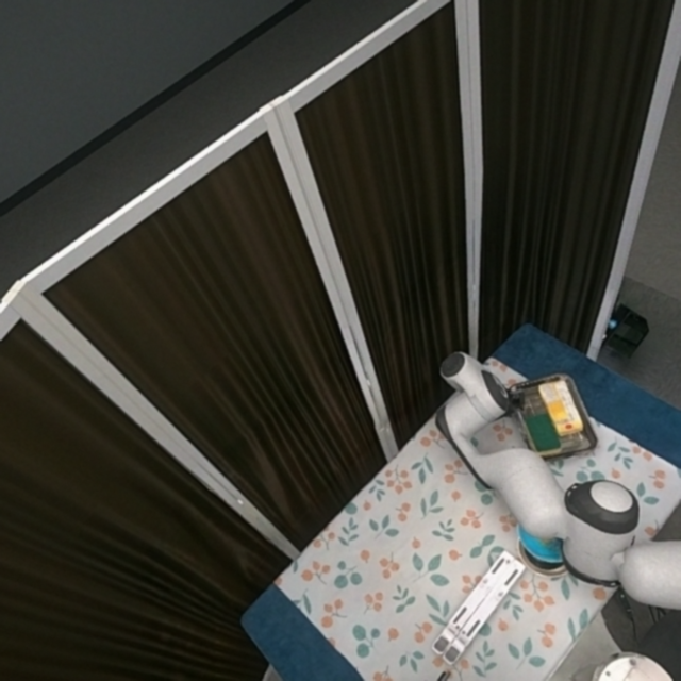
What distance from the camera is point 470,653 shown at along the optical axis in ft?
4.309

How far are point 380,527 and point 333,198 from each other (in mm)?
875

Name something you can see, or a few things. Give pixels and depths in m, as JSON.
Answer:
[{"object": "dark box", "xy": [632, 327], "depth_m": 2.495}, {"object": "white folding laptop stand", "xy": [487, 600], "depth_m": 1.352}, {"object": "green sponge", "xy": [538, 426], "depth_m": 1.555}]

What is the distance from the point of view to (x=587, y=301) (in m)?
2.021

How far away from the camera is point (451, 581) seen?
1.410m

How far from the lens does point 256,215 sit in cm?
105.2

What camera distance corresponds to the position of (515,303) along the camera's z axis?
1.900 meters

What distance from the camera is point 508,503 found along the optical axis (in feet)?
3.670

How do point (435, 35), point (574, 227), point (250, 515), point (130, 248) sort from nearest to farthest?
point (130, 248)
point (435, 35)
point (250, 515)
point (574, 227)

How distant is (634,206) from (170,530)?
153.7 centimetres

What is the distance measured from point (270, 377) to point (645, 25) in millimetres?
1137

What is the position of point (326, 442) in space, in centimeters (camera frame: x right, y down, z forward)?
(-4.2, 29.9, 168.2)

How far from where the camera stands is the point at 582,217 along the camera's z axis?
167.1cm

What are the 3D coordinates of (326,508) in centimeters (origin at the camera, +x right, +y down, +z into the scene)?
(-4.8, 56.2, 192.1)

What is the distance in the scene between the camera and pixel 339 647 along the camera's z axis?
1381 mm

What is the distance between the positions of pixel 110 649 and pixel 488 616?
2.761 feet

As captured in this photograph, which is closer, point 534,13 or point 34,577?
point 34,577

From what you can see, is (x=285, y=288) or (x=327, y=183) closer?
(x=327, y=183)
